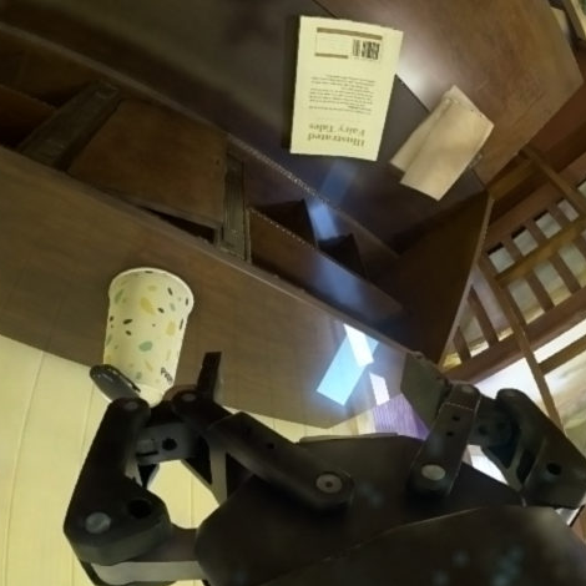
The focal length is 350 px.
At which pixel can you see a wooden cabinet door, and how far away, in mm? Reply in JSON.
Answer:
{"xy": [166, 170], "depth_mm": 323}

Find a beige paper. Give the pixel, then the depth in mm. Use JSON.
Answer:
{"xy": [424, 153], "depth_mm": 517}

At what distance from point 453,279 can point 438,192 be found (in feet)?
0.499

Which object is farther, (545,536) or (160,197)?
(160,197)

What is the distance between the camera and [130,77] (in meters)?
0.377

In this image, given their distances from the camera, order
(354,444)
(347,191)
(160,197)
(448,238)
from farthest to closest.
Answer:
(448,238) → (347,191) → (160,197) → (354,444)

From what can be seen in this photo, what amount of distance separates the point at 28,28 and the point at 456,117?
2.048 ft

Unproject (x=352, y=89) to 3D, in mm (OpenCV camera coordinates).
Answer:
(81, -271, 413)

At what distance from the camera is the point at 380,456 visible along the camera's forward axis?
86 mm

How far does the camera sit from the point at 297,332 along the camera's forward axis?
1.334 feet

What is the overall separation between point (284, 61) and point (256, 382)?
0.442 metres

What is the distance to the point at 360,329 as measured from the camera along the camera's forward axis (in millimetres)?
420

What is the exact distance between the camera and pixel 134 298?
28.4cm

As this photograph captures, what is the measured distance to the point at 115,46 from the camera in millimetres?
339

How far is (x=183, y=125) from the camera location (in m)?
0.410

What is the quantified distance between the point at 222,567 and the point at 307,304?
32.3 cm

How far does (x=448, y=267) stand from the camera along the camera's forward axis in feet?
1.926

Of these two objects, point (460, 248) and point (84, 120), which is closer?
point (84, 120)

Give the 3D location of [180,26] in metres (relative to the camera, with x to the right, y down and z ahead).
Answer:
(-0.133, -0.336, 0.340)
